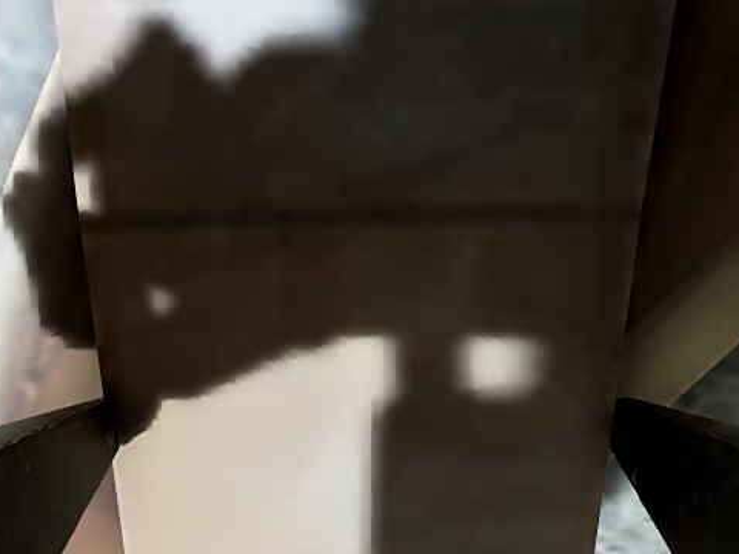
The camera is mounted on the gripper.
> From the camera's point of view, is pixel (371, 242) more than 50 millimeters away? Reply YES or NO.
YES
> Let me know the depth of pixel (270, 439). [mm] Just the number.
101
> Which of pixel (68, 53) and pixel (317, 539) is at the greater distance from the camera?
pixel (317, 539)
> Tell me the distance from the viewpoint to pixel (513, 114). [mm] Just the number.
77
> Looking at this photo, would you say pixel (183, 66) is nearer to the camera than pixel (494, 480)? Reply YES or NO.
YES
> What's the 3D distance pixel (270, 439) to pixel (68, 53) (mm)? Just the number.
58
